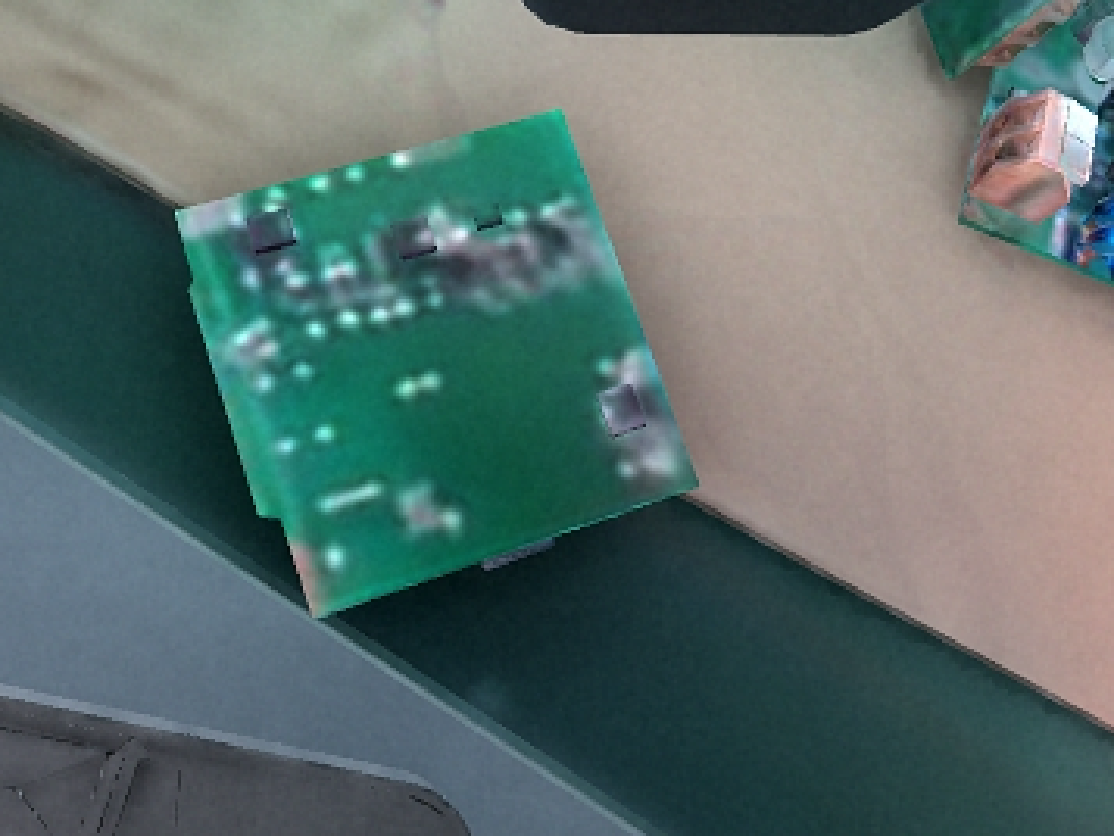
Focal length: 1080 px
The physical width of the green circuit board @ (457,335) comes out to 1.8 inches.
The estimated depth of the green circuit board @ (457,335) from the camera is 4.7 inches.
